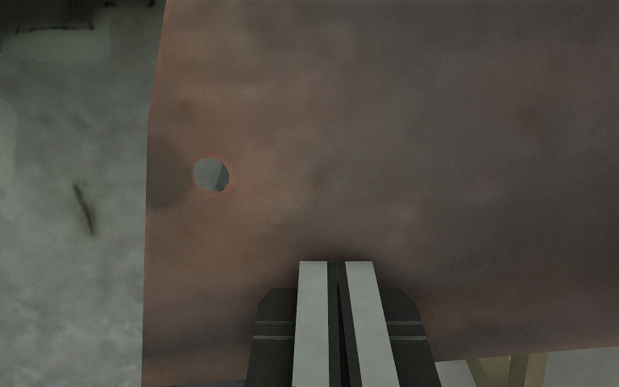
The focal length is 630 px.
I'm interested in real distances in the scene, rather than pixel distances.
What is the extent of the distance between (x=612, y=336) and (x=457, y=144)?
5.0 cm

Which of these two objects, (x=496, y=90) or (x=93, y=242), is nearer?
(x=496, y=90)

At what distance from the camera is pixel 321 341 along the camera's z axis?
0.094 m

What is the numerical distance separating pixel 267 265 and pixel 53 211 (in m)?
0.990

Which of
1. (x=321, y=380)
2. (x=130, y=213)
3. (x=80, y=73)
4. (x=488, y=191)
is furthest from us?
(x=130, y=213)

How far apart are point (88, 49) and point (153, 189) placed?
902 millimetres

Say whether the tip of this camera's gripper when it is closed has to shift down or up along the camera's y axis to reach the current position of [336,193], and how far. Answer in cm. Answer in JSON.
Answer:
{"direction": "up", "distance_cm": 2.4}

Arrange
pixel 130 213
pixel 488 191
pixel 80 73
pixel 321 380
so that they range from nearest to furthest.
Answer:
pixel 321 380
pixel 488 191
pixel 80 73
pixel 130 213

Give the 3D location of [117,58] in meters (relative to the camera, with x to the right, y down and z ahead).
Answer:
(-0.287, -0.201, 0.944)

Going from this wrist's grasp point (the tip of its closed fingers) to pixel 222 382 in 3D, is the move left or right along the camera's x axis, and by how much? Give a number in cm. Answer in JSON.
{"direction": "left", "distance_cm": 6.9}

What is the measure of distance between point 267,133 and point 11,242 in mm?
1051

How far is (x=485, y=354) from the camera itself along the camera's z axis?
0.124 metres

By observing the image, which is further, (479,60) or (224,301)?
(224,301)

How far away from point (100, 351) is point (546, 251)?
1109mm

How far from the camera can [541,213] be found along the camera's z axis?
0.112 metres

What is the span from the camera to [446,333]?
123 mm

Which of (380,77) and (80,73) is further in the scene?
(80,73)

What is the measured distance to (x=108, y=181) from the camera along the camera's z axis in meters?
1.007

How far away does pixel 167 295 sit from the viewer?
0.124 meters

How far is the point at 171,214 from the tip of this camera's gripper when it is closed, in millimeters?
37

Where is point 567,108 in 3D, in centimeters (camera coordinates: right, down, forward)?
(4.2, -1.4, 10.4)

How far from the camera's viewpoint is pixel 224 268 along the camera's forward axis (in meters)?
0.121

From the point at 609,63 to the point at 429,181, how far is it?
34mm

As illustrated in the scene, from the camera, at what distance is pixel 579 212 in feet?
0.364

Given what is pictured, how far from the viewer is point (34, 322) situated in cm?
109.0

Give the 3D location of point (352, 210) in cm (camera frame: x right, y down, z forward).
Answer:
(0.8, 0.3, 11.4)

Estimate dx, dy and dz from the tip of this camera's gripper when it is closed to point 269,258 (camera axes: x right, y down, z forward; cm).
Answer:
(-1.2, -1.2, 0.3)
